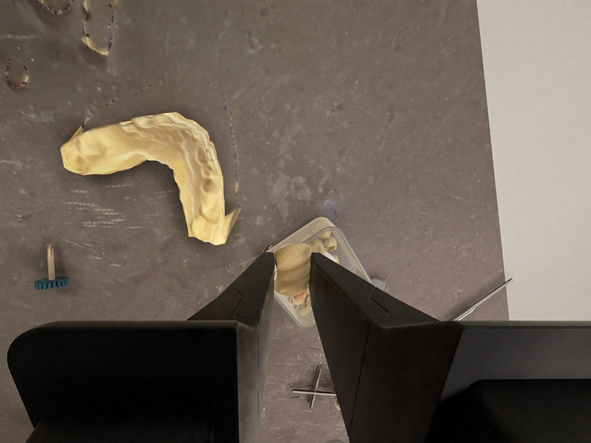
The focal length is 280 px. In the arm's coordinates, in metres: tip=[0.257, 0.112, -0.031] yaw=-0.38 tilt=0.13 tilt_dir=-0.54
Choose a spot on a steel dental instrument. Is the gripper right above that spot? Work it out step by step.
Steel dental instrument: at (456, 317)
Where the gripper would land: (270, 222)
Error right in the image ≈ 0.133 m
Error up in the image ≈ -0.075 m
Image right, in the arm's axes = (cos(yaw), sin(yaw)) = (cos(-0.38), sin(-0.38)) = (0.929, -0.371)
Image up, in the arm's axes = (-sin(yaw), cos(yaw)) = (0.371, 0.929)
Move = error right * image right + error up * image up = 0.133 * (0.929, -0.371) + (-0.075) * (0.371, 0.929) = (0.096, -0.119) m
Target = tip + move = (0.257, 0.112) + (0.096, -0.119) = (0.353, -0.007) m
Distance to move = sqrt(0.096^2 + (-0.119)^2) = 0.153 m
Lined up (within 0.02 m)? 0.153 >= 0.02, so no
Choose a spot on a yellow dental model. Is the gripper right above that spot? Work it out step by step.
Yellow dental model: at (98, 143)
Where the gripper would land: (270, 222)
Error right in the image ≈ -0.068 m
Error up in the image ≈ 0.044 m
Image right, in the arm's axes = (cos(yaw), sin(yaw)) = (cos(-0.38), sin(-0.38)) = (0.929, -0.371)
Image up, in the arm's axes = (-sin(yaw), cos(yaw)) = (0.371, 0.929)
Move = error right * image right + error up * image up = -0.068 * (0.929, -0.371) + 0.044 * (0.371, 0.929) = (-0.047, 0.066) m
Target = tip + move = (0.257, 0.112) + (-0.047, 0.066) = (0.210, 0.178) m
Distance to move = sqrt((-0.047)^2 + 0.066^2) = 0.081 m
Lined up (within 0.02 m)? 0.081 >= 0.02, so no
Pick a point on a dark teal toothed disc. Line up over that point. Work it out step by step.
Dark teal toothed disc: at (42, 285)
Where the gripper would land: (270, 222)
Error right in the image ≈ -0.109 m
Error up in the image ≈ -0.021 m
Image right, in the arm's axes = (cos(yaw), sin(yaw)) = (cos(-0.38), sin(-0.38)) = (0.929, -0.371)
Image up, in the arm's axes = (-sin(yaw), cos(yaw)) = (0.371, 0.929)
Move = error right * image right + error up * image up = -0.109 * (0.929, -0.371) + (-0.021) * (0.371, 0.929) = (-0.109, 0.021) m
Target = tip + move = (0.257, 0.112) + (-0.109, 0.021) = (0.148, 0.133) m
Distance to move = sqrt((-0.109)^2 + 0.021^2) = 0.111 m
Already lined up (within 0.02 m)? 0.111 >= 0.02, so no
